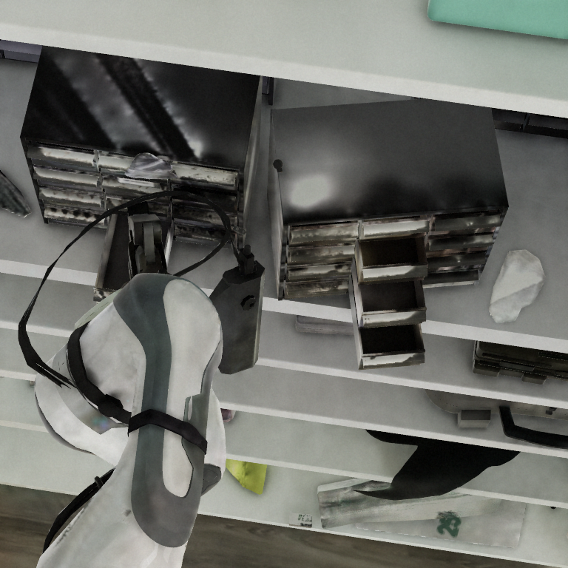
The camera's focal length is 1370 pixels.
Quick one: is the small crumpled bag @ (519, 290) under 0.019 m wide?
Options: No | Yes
No
